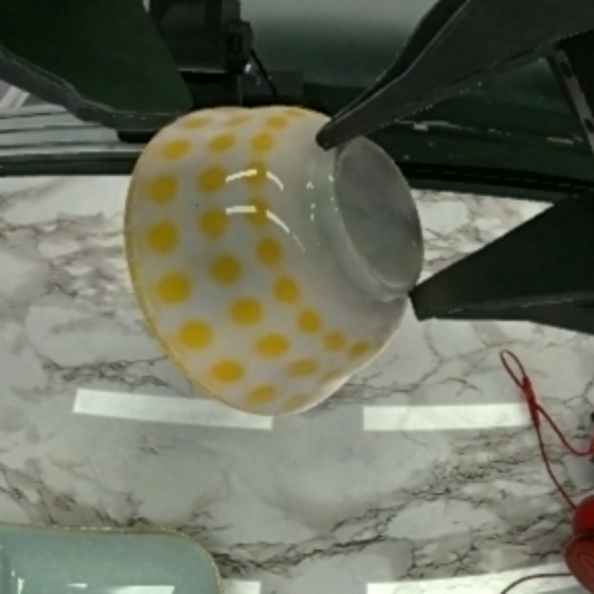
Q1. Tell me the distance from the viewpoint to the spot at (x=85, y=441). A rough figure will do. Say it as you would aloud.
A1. Thirty-one centimetres

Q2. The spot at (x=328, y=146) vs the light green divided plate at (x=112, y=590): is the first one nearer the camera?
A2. Yep

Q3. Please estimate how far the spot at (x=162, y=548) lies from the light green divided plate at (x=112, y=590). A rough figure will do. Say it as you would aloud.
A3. Five centimetres

